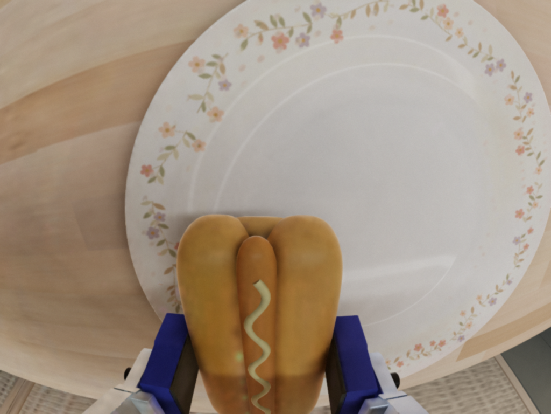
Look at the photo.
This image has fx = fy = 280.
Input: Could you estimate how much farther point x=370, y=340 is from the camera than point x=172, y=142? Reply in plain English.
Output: 6.6 centimetres more distance.
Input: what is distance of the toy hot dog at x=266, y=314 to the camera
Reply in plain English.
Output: Looks like 7.2 centimetres.
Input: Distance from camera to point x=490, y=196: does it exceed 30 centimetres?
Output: Nope.
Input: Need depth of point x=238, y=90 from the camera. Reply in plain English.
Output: It's about 10.7 centimetres away.
